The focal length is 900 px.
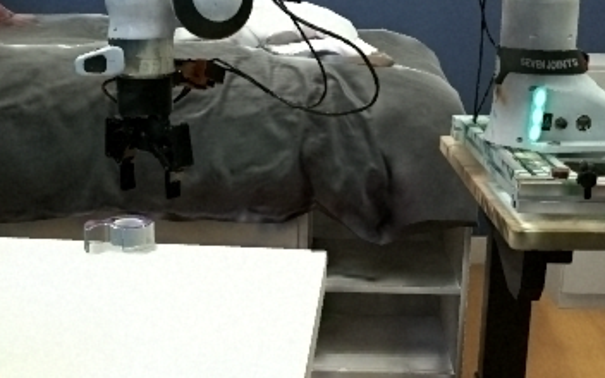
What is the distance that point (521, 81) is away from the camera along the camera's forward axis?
1292 millimetres

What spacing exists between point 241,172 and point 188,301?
132.8 cm

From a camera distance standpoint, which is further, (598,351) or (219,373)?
(598,351)

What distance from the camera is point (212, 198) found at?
2137mm

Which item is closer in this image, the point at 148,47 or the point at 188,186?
the point at 148,47

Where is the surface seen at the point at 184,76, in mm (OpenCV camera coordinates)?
(-162, -155, 1242)

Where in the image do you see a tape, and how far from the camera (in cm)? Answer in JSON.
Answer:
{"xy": [116, 231], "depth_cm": 94.7}

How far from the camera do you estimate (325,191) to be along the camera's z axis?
2.13 m

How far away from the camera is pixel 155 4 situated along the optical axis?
117.1cm

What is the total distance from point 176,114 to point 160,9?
0.98 meters

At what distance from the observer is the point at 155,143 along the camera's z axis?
1.22 metres

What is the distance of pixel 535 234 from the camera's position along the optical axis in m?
1.08

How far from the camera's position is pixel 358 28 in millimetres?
3092

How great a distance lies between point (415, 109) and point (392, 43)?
76.5 cm

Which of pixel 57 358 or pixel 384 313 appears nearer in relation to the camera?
pixel 57 358

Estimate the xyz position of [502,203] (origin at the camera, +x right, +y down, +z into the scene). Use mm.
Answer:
(270, 20, 1199)

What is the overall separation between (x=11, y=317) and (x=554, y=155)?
0.82 metres

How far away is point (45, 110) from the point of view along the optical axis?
7.050 feet
